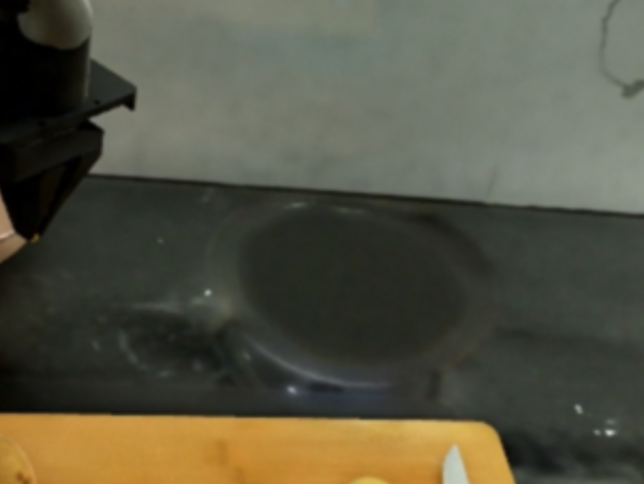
camera range to the spot at column 542, row 82:
1.058 m
camera range to the spot at column 341, row 288:
1.006 m
camera range to the spot at column 215, row 478:
0.823 m
camera range to the spot at column 570, row 58:
1.049 m
